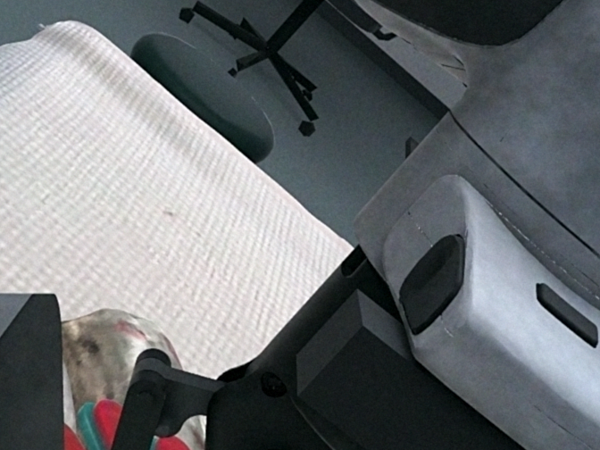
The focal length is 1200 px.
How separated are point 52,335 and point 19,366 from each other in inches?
0.54

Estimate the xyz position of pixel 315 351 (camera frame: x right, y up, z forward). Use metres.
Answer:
(0.004, -0.033, 0.314)

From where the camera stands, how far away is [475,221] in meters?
0.321

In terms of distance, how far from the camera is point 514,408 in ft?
0.959

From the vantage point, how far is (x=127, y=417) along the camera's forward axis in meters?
0.376

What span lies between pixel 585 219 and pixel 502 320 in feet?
0.160

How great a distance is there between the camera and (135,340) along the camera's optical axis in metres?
0.658

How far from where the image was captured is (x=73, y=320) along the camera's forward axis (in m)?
0.682

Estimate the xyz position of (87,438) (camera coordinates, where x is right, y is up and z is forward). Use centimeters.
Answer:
(-9.1, -9.2, 51.5)

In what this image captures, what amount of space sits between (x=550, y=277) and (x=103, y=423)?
0.840ft

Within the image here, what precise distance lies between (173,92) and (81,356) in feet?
4.233

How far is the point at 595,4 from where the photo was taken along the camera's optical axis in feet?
1.082

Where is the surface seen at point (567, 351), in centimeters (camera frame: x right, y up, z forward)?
(6.6, -3.1, 30.4)

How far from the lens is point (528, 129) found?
0.334m

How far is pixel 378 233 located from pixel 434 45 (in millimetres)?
71

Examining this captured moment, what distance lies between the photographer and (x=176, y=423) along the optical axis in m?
0.385

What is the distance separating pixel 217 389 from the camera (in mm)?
384
